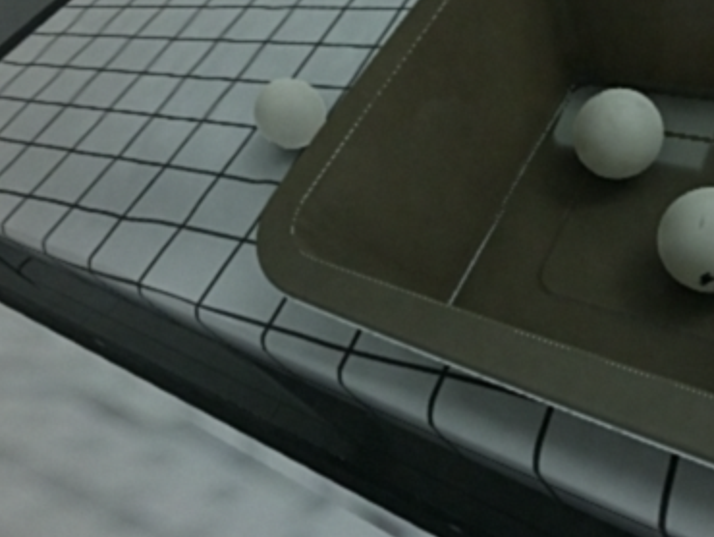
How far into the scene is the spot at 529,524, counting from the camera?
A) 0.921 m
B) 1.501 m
A)
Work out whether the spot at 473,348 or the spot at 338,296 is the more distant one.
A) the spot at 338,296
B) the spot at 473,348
A)
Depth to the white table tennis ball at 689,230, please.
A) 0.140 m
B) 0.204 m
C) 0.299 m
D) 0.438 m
B)
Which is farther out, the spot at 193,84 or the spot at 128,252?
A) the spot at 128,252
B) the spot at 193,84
B)
